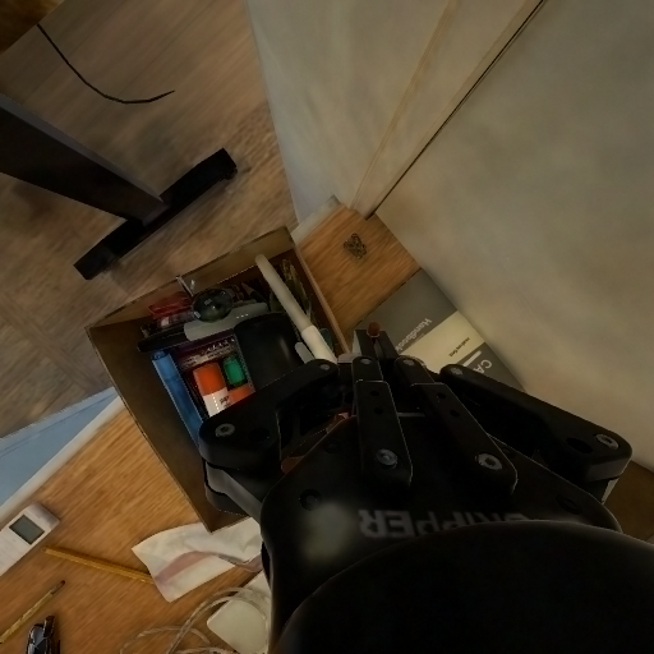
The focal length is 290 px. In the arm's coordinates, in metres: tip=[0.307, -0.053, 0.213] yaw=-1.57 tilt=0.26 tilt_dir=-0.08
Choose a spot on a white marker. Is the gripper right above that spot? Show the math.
White marker: at (285, 296)
Going straight down, the gripper lands at: (338, 315)
Offset right in the picture ≈ -0.060 m
Offset up in the picture ≈ 0.022 m
Picture right, in the arm's axes = (cos(yaw), sin(yaw)) = (cos(-1.57), sin(-1.57)) = (0.001, -1.000)
Picture up, in the arm's axes = (-sin(yaw), cos(yaw)) = (1.000, 0.001)
Move = offset right × picture right + offset up × picture up = -0.060 × (0.001, -1.000) + 0.022 × (1.000, 0.001) = (0.022, 0.060) m
Goal = tip + move = (0.307, -0.053) + (0.022, 0.060) = (0.329, 0.007) m
Length of the move = √(0.022² + 0.060²) = 0.064 m
Lined up (within 0.02 m)? 0.064 ≥ 0.02, so no
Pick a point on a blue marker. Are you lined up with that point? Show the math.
Blue marker: at (179, 396)
Going straight down, the gripper lands at: (338, 315)
Offset right in the picture ≈ -0.162 m
Offset up in the picture ≈ -0.084 m
Picture right, in the arm's axes = (cos(yaw), sin(yaw)) = (cos(-1.57), sin(-1.57)) = (0.001, -1.000)
Picture up, in the arm's axes = (-sin(yaw), cos(yaw)) = (1.000, 0.001)
Move = offset right × picture right + offset up × picture up = -0.162 × (0.001, -1.000) + (-0.084) × (1.000, 0.001) = (-0.084, 0.162) m
Goal = tip + move = (0.307, -0.053) + (-0.084, 0.162) = (0.223, 0.109) m
Length of the move = √((-0.084)² + 0.162²) = 0.182 m
Lined up (within 0.02 m)? 0.182 ≥ 0.02, so no
